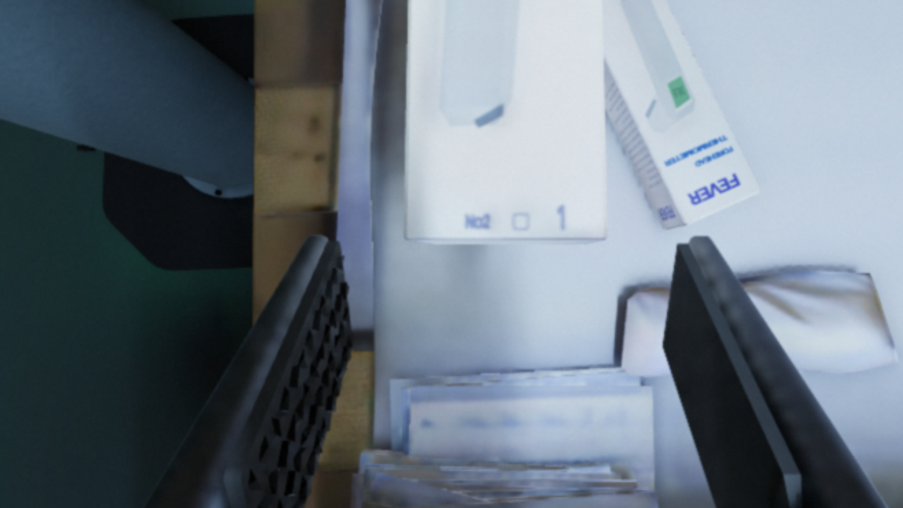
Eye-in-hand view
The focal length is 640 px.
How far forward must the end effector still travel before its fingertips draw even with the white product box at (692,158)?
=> 8 inches more.
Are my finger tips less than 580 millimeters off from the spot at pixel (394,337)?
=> yes
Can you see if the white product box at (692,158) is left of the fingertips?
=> no
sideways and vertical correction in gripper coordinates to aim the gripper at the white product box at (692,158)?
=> The gripper should go 4 inches right and 3 inches down.
